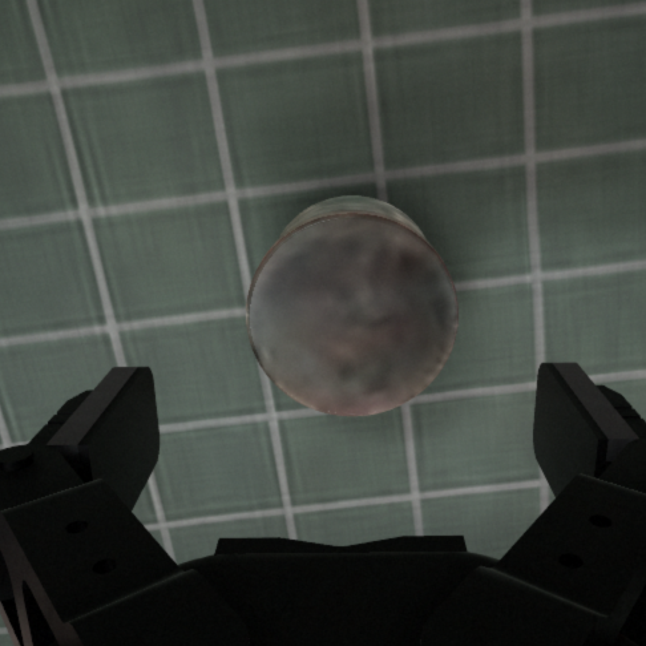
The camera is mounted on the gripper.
Check whether pixel column 59, row 109 lies at a greater depth than pixel column 76, row 423. (yes/no) yes
What is the depth value of pixel column 334, row 544? 10.5 inches
What's the z-distance of pixel column 144, row 326 from the camera? 9.5 inches
Tell me how far into the scene pixel column 140, row 89 sits, measured from the camera. 8.6 inches
